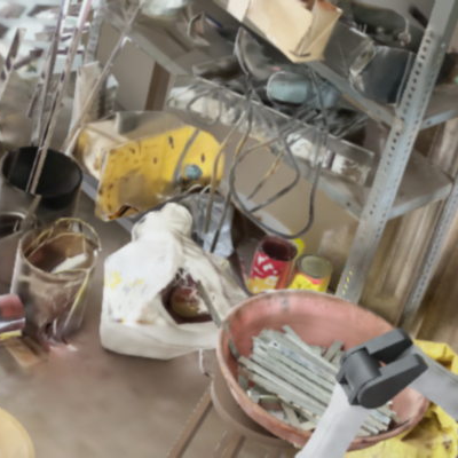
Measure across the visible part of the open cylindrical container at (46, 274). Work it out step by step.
Real size ≈ 20.2 cm
Edges: (15, 266), (90, 287)
Size in the image = √((90 − 15)² + (287 − 266)²) = 78 px
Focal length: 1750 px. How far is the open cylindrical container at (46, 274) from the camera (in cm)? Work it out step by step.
Depth = focal length × real size / size in the image = 1750 × 20.2 / 78 = 453.2 cm
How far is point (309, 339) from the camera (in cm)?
372.4
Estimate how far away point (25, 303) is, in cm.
454.3
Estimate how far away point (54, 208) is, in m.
4.56
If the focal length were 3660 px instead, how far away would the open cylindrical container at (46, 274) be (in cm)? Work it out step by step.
Depth = focal length × real size / size in the image = 3660 × 20.2 / 78 = 947.8 cm
